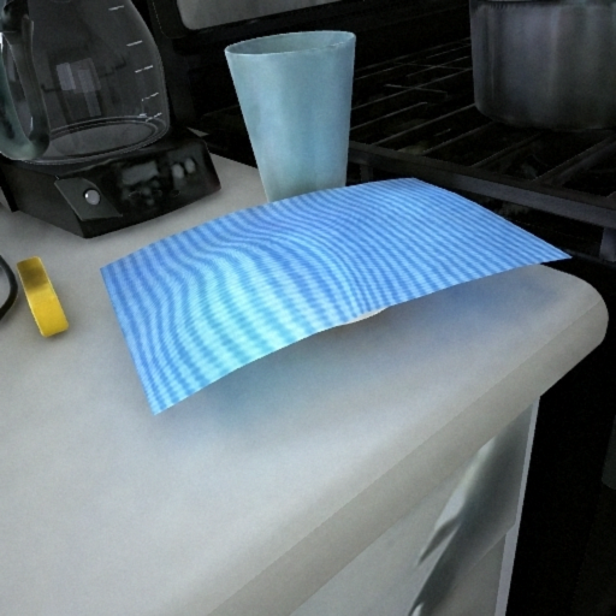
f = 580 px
- Is the black coffee maker @ column 101, row 190 nearer the camera than the teal cup @ column 280, row 84, or is it the reverse?
- Pretty sure it's the teal cup.
- Looking at this photo, would you say the spot at pixel column 270, row 401 is nearer to the camera than the black stovetop @ column 592, row 211? (Y/N)
- Y.
- How far away does the blue fabric @ column 353, row 254 sit from the point where this was shot?
- I'd say 316 millimeters.
- How far does the camera sit from the spot at pixel column 584, row 551?
- 499 millimeters, roughly.
- Can you see whether the spot at pixel column 268, row 498 or the spot at pixel column 454, row 350 is farther from the camera?
- The spot at pixel column 454, row 350, by depth.
